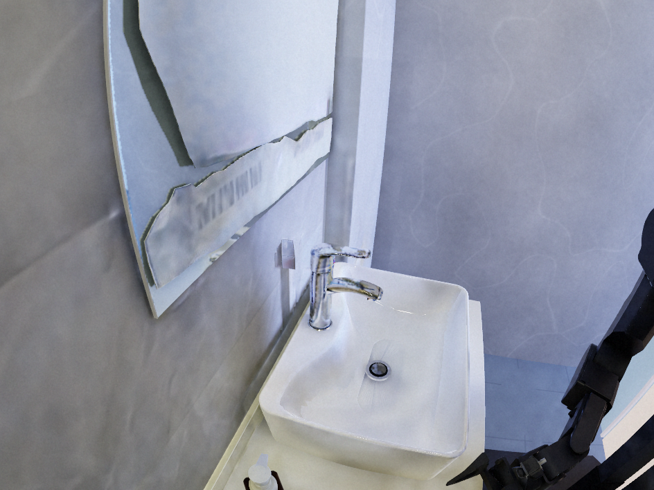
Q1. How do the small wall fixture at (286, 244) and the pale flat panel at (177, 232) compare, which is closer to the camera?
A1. The pale flat panel

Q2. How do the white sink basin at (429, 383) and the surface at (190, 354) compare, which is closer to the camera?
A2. The surface at (190, 354)

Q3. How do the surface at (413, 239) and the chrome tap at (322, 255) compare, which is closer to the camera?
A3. The chrome tap at (322, 255)

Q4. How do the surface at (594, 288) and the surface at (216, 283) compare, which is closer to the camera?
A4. The surface at (216, 283)

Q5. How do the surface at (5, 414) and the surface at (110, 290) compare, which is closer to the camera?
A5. The surface at (5, 414)

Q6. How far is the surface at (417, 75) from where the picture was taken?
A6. 43.3 inches

